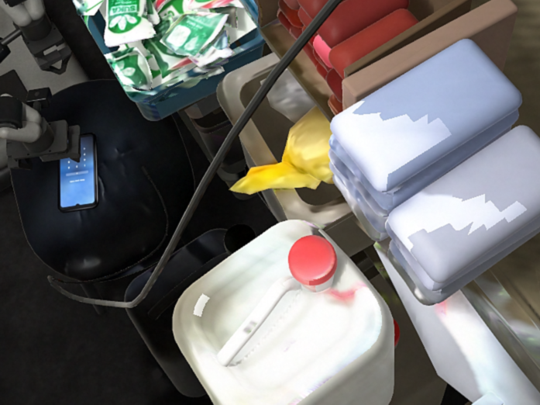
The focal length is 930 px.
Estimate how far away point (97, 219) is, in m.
1.833
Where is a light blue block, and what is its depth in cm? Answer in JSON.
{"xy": [482, 99], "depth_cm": 112.2}
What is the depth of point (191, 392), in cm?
197.5
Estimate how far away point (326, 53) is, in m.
1.251
